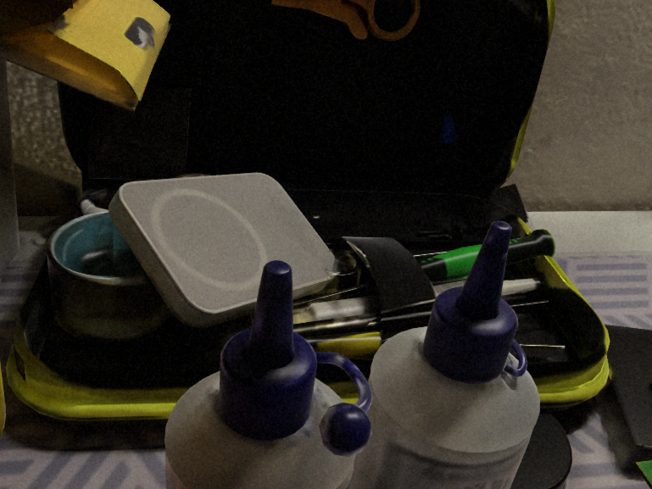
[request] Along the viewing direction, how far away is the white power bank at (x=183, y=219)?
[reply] 30.9 centimeters.
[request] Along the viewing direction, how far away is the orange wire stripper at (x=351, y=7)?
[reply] 36.0 centimeters.
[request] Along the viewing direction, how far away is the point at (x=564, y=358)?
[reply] 34.0 centimeters.
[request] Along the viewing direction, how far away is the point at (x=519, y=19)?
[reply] 39.4 centimeters.
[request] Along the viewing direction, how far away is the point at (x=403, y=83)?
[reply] 40.3 centimeters.
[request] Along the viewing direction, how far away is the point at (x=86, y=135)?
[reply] 39.0 centimeters.
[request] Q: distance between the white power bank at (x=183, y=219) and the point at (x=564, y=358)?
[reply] 19.4 centimeters.
